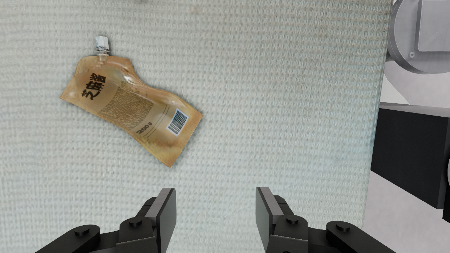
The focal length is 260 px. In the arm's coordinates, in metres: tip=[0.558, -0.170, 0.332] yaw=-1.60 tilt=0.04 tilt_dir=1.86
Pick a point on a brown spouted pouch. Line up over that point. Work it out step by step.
Brown spouted pouch: at (165, 138)
Where the gripper would land: (224, 133)
Offset right in the image ≈ -0.082 m
Offset up in the image ≈ -0.003 m
Image right, in the arm's axes = (cos(yaw), sin(yaw)) = (cos(-1.60), sin(-1.60)) = (-0.029, -1.000)
Image up, in the arm's axes = (-sin(yaw), cos(yaw)) = (1.000, -0.029)
Move = offset right × image right + offset up × image up = -0.082 × (-0.029, -1.000) + (-0.003) × (1.000, -0.029) = (-0.001, 0.082) m
Goal = tip + move = (0.558, -0.170) + (-0.001, 0.082) = (0.557, -0.088) m
Length of the move = √((-0.001)² + 0.082²) = 0.082 m
Lined up before moving (within 0.02 m)? 0.082 ≥ 0.02, so no
